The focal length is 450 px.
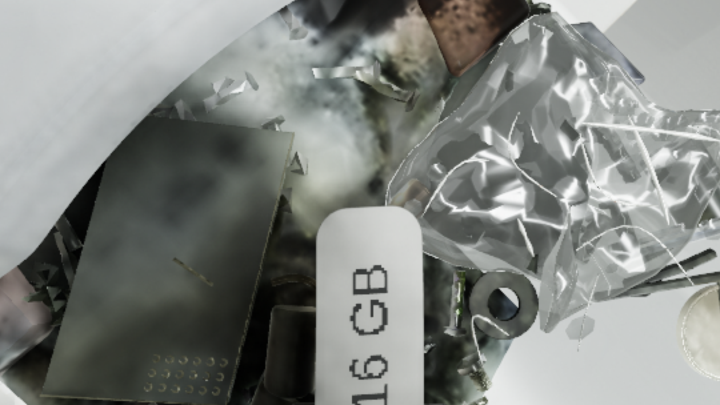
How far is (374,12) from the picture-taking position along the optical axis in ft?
0.304

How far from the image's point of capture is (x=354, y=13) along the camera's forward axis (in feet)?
0.309

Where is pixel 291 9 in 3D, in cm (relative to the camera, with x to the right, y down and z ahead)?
(-1.4, -3.9, 9.4)

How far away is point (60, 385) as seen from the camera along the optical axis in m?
0.079

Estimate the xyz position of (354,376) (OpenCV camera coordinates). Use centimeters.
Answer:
(-0.1, 2.7, 6.8)

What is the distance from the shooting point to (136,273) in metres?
0.082

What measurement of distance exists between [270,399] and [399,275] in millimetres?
36

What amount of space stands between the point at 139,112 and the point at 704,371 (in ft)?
0.393

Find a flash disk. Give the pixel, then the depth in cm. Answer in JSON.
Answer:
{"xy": [371, 276], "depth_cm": 7.0}

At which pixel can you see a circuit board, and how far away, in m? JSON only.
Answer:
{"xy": [142, 252], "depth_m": 0.082}

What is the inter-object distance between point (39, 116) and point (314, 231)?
53 mm

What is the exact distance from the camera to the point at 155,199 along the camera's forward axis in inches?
3.27

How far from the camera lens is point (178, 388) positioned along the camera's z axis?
81 millimetres

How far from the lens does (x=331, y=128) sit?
0.295 ft

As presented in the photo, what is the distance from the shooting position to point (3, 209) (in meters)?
0.045

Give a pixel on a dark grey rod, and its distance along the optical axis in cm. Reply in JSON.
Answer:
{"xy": [710, 256], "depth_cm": 9.8}

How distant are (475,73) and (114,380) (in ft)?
0.300
